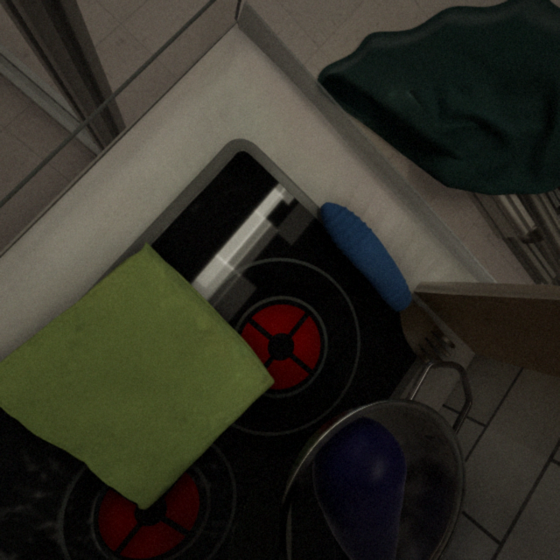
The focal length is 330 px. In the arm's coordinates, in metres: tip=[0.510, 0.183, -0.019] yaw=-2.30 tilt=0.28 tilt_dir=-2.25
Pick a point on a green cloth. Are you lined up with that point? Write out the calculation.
Green cloth: at (143, 365)
Where the gripper would land: (256, 443)
Gap right in the picture ~ -0.062 m
Gap up in the picture ~ 0.054 m
Picture right, in the arm's axes = (cos(yaw), sin(yaw)) = (cos(-2.30), sin(-2.30)) = (-0.666, -0.746)
Picture up, in the arm's axes = (-sin(yaw), cos(yaw)) = (0.746, -0.666)
Move = gap right * picture right + gap up * picture up = -0.062 * (-0.666, -0.746) + 0.054 * (0.746, -0.666) = (0.082, 0.010) m
Target = tip + move = (0.510, 0.183) + (0.082, 0.010) = (0.592, 0.193) m
Length of the move = sqrt(0.082**2 + 0.010**2) = 0.083 m
Lined up (within 0.02 m)? 0.083 >= 0.02, so no
